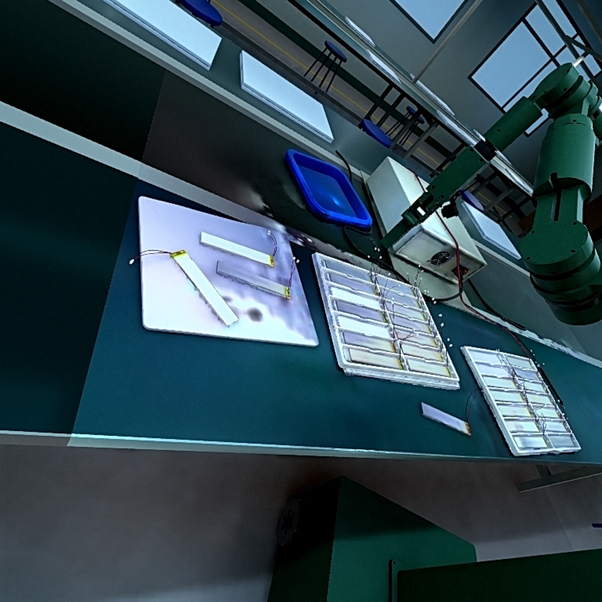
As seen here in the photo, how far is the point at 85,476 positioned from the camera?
912 millimetres

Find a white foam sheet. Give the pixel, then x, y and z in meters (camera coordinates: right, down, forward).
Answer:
[163,223], at (-0.200, -0.112, 0.514)

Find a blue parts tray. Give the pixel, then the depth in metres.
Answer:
(320,175), 0.985 metres

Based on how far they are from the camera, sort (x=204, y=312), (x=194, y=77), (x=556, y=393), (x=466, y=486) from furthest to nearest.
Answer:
(x=466, y=486) → (x=556, y=393) → (x=194, y=77) → (x=204, y=312)

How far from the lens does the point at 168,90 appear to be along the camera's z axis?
2.555ft

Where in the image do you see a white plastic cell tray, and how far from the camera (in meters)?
[496,368], 0.866 meters

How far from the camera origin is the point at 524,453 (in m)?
0.715

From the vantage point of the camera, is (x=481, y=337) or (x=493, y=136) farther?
(x=481, y=337)

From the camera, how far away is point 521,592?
2.152ft

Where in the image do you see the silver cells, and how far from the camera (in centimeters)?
[434,368], 69.8 centimeters

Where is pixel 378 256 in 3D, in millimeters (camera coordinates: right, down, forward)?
(199, -114, 907)

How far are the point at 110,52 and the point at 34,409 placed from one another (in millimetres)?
763

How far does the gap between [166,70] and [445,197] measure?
702mm

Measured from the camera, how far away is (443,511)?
1551 mm

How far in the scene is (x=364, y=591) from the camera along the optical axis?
83.0 centimetres

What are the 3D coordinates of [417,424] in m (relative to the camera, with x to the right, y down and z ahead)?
(0.196, 0.208, 0.596)

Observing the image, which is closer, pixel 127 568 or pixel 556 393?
pixel 127 568

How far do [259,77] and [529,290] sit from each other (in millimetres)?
1425

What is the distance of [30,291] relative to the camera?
364 mm

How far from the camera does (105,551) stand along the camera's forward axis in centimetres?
85.2

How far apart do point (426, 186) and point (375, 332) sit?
2.157ft
